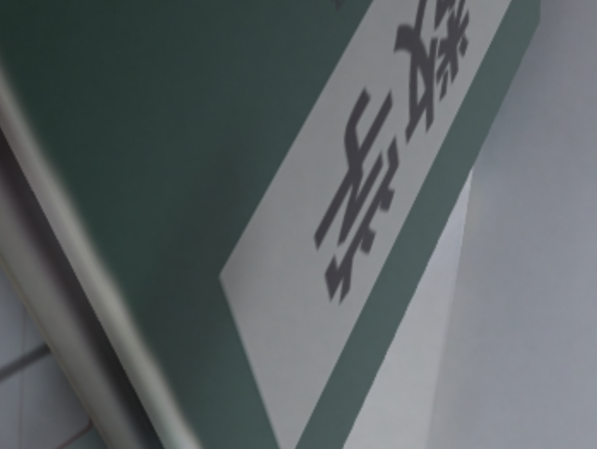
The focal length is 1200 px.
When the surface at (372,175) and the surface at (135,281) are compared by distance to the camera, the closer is the surface at (135,281).
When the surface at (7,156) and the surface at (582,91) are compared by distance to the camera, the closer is the surface at (7,156).
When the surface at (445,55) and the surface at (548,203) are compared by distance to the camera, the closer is the surface at (445,55).
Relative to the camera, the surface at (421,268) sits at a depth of 29.0 cm.
